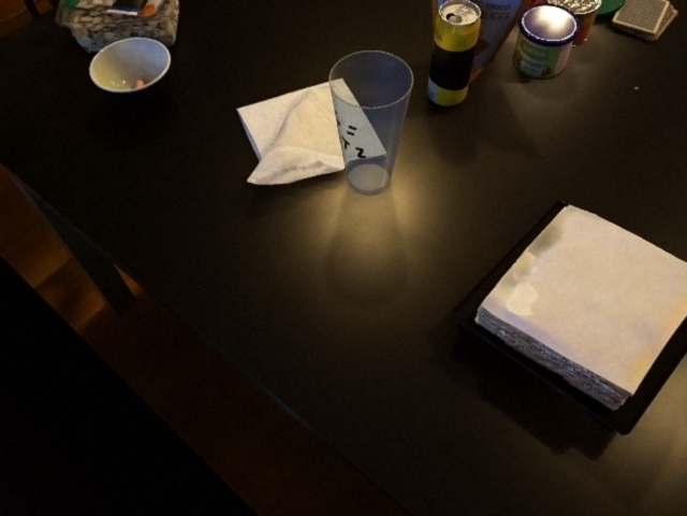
Determine whether the soda can near (453, 32) or the clear rectangular container near (125, 29) is closer to the camera.
From the camera's viewpoint, the closer of the soda can near (453, 32) and the clear rectangular container near (125, 29) is the soda can.

what is distance of the cards near (647, 15) to the camera
(in cm) Round it.
The photo places the cards near (647, 15) at a depth of 95 cm.

What's the camera depth reading for the tall cup near (363, 118) in cm? Round it.
The photo places the tall cup near (363, 118) at a depth of 65 cm.

Please report the distance between the lens and the spot at pixel (629, 161). (in cm) Round it.
Measured from the camera, the spot at pixel (629, 161) is 81 cm away.

is the spot at pixel (485, 302) further away than 30 cm from cam
True or false?
true

Report the depth value at the spot at pixel (11, 410). (in cm) Round it.
In camera coordinates, the spot at pixel (11, 410) has a depth of 94 cm.

